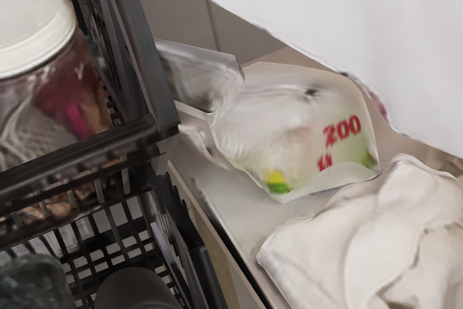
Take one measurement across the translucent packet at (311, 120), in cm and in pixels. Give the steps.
True span ≈ 13.2 cm
Opposite edges: (216, 147), (366, 106)
Span in pixels = √((366 - 216)² + (147 - 106)²) = 156 px
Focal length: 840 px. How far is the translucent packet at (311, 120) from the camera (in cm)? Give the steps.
Distance from the camera = focal length × true span / span in pixels = 840 × 13.2 / 156 = 71.1 cm
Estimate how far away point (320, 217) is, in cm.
57.0
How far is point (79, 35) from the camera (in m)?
0.533
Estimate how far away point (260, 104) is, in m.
0.667
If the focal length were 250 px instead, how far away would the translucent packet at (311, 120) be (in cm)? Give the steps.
Distance from the camera = focal length × true span / span in pixels = 250 × 13.2 / 156 = 21.2 cm
